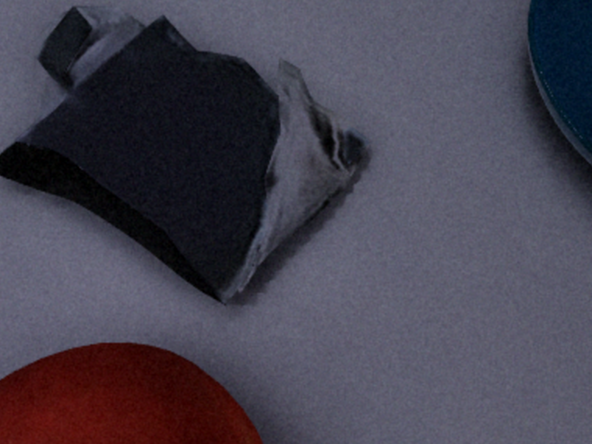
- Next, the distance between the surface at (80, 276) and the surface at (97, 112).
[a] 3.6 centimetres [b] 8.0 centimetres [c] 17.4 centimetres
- a
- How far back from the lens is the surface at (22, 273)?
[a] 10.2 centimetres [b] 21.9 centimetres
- a
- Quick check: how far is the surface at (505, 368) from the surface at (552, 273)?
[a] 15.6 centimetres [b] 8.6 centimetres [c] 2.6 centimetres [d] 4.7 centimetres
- c
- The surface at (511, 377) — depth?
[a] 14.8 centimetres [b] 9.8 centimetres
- b
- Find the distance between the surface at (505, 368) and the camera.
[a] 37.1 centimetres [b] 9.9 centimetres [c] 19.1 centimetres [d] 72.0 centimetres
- b
